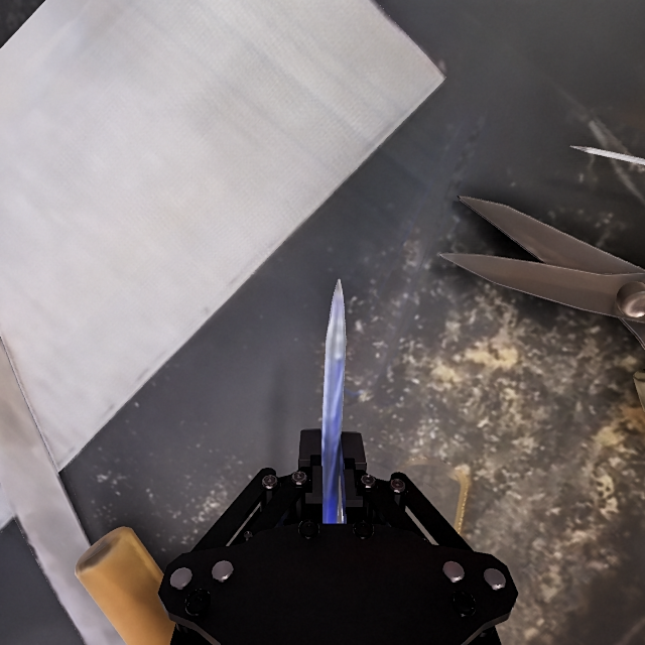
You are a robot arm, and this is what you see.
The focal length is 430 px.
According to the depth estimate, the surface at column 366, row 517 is 13.7 cm from the camera.
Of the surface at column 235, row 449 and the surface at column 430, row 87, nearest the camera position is the surface at column 430, row 87.
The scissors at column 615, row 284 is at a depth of 18.4 cm.
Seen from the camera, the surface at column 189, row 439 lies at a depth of 23.5 cm.
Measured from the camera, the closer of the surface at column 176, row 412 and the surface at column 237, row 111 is the surface at column 237, row 111.
